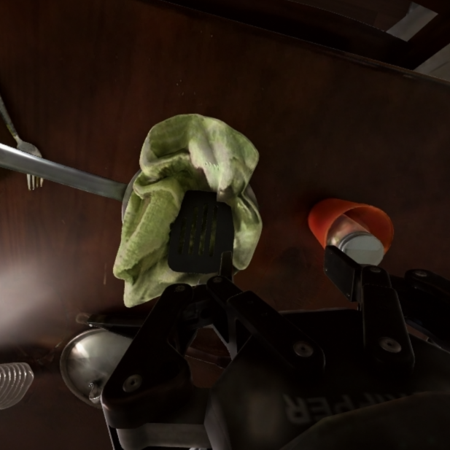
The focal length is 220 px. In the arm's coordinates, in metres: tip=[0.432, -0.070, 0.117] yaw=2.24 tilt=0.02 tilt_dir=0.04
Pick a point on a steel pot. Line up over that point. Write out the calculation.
Steel pot: pixel (94, 185)
Going straight down, the gripper lands at: (262, 225)
Error right in the image ≈ -0.181 m
Error up in the image ≈ 0.053 m
Image right, in the arm's axes = (cos(yaw), sin(yaw)) = (cos(2.24), sin(2.24)) = (-0.620, 0.784)
Image up, in the arm's axes = (-sin(yaw), cos(yaw)) = (-0.784, -0.620)
Move = error right * image right + error up * image up = -0.181 * (-0.620, 0.784) + 0.053 * (-0.784, -0.620) = (0.071, -0.175) m
Target = tip + move = (0.432, -0.070) + (0.071, -0.175) = (0.503, -0.245) m
Length of the move = sqrt(0.071^2 + (-0.175)^2) = 0.189 m
Lined up before moving (within 0.02 m)? 0.189 >= 0.02, so no
